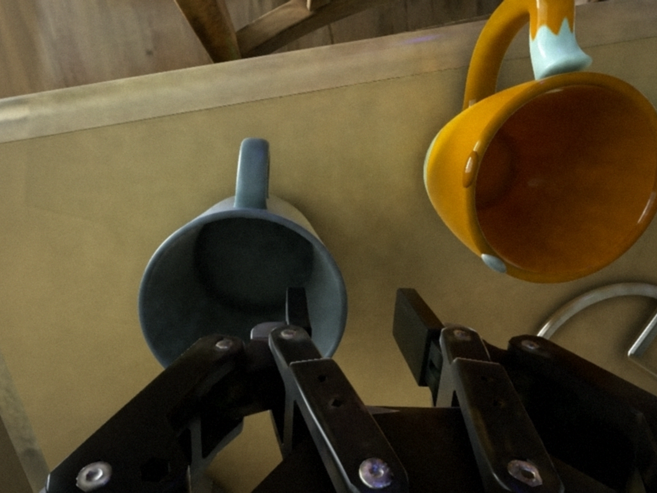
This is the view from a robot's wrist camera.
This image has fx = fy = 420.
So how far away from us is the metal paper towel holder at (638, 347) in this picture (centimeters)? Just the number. 30.0
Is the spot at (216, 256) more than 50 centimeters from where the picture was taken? nope
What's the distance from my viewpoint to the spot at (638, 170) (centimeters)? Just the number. 18.8
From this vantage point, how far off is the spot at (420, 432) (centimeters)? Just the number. 9.0
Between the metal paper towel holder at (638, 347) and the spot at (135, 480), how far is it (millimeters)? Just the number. 338
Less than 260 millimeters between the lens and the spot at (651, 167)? yep
